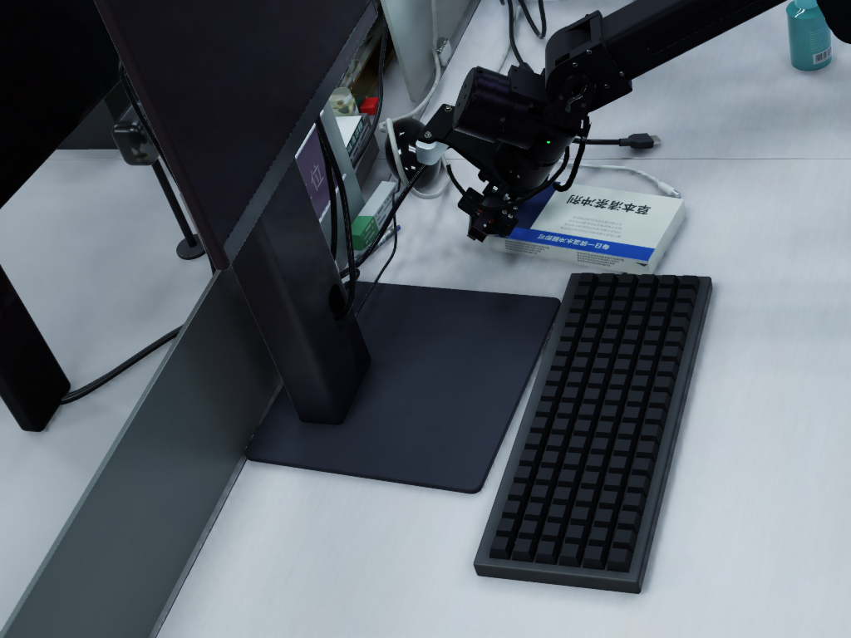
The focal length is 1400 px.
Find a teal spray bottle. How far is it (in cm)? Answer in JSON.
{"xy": [802, 46], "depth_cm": 155.0}
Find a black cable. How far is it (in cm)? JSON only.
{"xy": [346, 216], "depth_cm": 130.2}
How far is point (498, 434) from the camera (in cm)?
127.3
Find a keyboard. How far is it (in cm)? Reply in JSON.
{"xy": [626, 397], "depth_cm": 125.1}
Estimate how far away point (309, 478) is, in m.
1.301
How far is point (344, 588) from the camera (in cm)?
119.6
